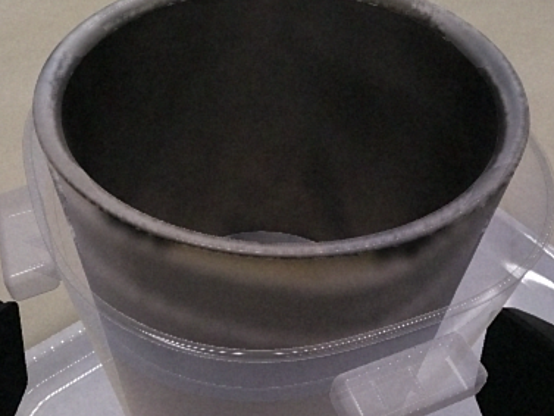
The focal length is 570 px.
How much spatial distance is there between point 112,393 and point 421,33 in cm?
19.4

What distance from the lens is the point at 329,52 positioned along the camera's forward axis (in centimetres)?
11.4

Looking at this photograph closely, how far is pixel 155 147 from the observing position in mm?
118

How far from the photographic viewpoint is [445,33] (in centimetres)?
9.6

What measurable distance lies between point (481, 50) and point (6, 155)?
1.002 ft

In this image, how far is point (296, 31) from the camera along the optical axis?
0.11 meters

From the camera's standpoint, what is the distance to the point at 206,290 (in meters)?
0.07

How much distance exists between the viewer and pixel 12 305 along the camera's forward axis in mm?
113

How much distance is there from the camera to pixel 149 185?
4.77 inches

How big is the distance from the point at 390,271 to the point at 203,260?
0.02 metres

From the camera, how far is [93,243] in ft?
0.23

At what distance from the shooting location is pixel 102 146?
10.1 cm

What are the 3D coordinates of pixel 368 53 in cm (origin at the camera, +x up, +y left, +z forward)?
(3.0, -1.7, 11.0)

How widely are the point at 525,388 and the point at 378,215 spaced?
4.5 cm

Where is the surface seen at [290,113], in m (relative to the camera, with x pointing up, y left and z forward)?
(0.021, -0.003, 0.126)

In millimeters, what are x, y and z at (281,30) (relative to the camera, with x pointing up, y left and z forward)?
(35, -1, 113)

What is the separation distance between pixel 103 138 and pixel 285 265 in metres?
0.06

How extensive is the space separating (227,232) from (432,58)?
0.07 meters
